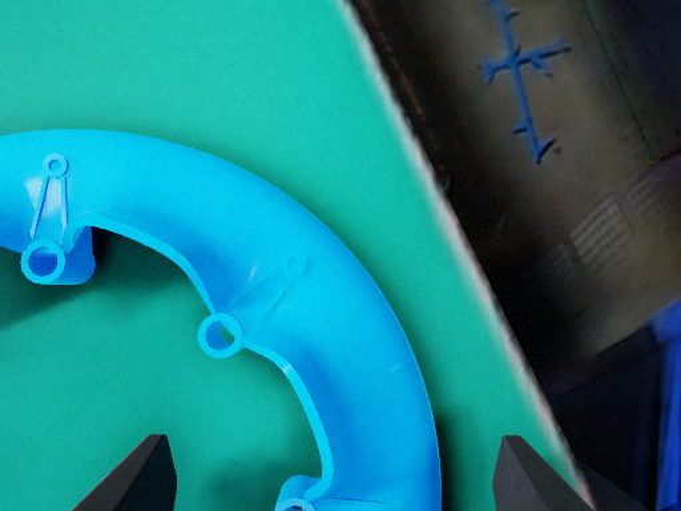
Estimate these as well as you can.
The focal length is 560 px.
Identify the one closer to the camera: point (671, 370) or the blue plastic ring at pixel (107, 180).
the blue plastic ring at pixel (107, 180)
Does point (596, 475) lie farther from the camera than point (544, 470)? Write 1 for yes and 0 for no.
1
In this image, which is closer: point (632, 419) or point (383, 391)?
point (383, 391)
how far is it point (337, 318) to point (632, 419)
0.679 metres
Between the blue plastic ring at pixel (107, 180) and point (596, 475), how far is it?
0.622 metres
